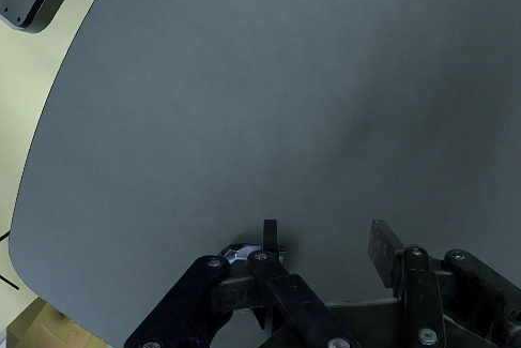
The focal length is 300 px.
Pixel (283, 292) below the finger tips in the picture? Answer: Yes.
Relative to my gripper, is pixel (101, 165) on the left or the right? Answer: Left, I think.
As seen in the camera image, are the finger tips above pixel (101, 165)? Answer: No.
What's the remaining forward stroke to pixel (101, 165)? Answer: I'd say 0.094 m.
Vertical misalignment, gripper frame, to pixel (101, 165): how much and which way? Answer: Roughly 0.016 m up.
